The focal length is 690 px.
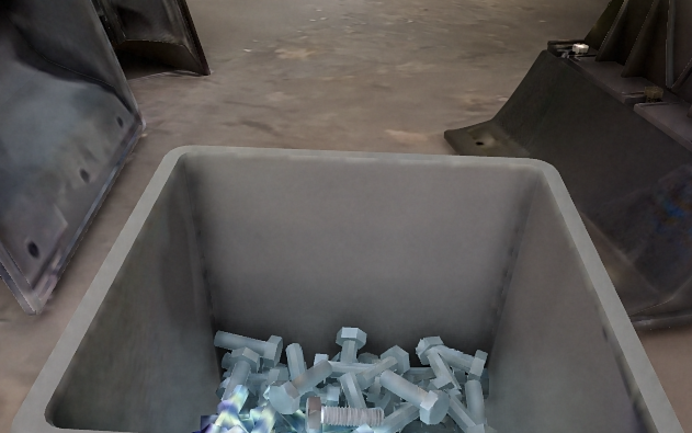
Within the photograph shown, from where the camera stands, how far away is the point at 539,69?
511 mm

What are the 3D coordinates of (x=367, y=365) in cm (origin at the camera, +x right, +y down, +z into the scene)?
(0.8, 5.1, 23.6)

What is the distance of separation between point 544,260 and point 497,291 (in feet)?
0.137

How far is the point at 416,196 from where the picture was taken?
23.0 centimetres

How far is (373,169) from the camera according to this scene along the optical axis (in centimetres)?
22.6

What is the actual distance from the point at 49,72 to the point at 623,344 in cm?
45.6

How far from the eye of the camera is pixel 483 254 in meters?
0.239

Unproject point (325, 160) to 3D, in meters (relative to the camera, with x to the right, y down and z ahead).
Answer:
(-0.007, -0.018, 0.225)

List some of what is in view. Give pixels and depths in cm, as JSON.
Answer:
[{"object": "silver bolt", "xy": [342, 416], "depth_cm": 21.1}]

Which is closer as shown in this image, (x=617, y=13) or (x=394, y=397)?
(x=394, y=397)

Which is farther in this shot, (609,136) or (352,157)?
(609,136)

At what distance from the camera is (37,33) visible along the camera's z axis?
0.493m

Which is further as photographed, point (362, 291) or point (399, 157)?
point (362, 291)

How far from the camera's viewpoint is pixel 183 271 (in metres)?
0.220

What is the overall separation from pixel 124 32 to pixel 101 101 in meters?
0.104

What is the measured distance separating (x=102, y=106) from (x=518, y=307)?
363mm

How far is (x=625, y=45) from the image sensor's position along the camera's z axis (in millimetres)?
467

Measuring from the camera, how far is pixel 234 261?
0.799ft
